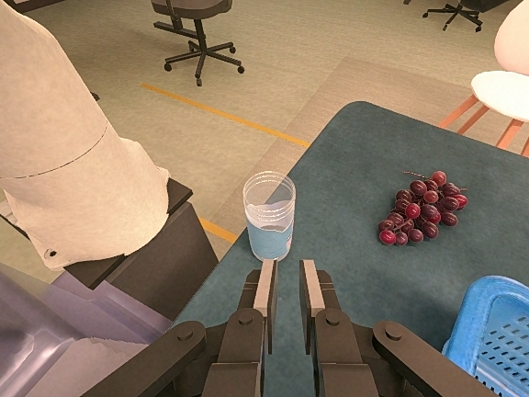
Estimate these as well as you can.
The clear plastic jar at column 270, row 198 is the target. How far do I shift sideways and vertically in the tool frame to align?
It's 0.021m left and 0.010m down.
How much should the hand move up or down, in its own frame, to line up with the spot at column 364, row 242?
Move 0.081m down.
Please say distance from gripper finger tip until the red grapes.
roughly 0.276m
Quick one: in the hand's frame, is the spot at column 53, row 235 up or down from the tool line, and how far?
Go 0.039m down.
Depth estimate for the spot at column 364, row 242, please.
Looks like 0.346m.
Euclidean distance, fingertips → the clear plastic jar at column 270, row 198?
0.184m in a straight line.
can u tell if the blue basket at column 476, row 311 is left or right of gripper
Should be right.
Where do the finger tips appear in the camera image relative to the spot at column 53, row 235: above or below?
The finger tips appear below the spot at column 53, row 235 in the camera image.
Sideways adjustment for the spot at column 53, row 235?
Best guess: 0.250m left.
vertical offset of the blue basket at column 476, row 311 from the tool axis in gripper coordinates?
Shift 0.066m down.
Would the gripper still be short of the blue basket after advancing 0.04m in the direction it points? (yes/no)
Yes
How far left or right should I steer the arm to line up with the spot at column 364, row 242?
Just about 0.105m right.
